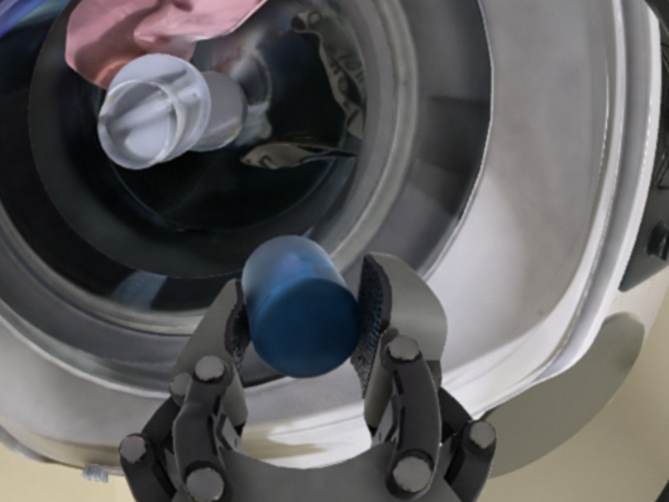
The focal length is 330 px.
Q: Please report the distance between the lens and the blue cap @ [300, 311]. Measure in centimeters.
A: 10.4
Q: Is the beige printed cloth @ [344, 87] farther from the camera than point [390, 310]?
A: Yes.
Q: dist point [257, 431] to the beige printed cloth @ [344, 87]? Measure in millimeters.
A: 327
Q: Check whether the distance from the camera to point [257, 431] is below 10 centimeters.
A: No.
